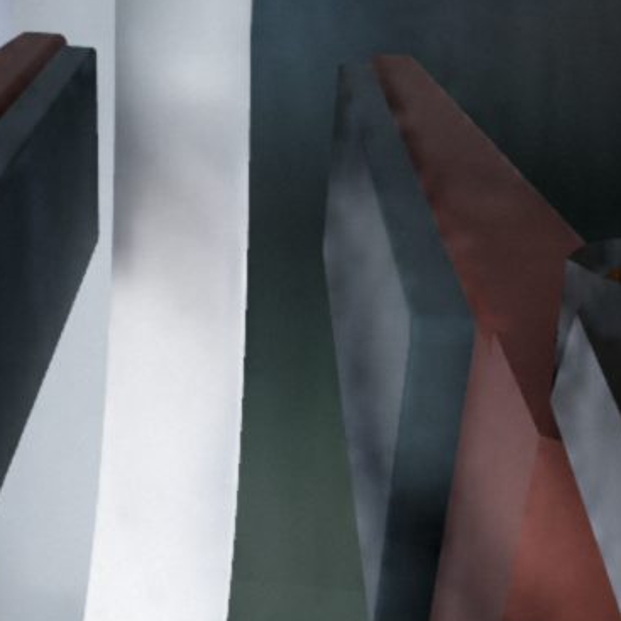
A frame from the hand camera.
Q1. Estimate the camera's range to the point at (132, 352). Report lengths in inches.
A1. Maybe 5 inches.

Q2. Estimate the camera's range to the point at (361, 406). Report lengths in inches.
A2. Maybe 3 inches.

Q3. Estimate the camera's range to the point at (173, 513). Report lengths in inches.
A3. Maybe 4 inches.

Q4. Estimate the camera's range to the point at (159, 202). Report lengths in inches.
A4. Maybe 5 inches.

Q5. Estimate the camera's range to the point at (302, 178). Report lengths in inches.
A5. Maybe 9 inches.

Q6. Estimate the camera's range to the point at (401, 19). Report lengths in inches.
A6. Maybe 9 inches.

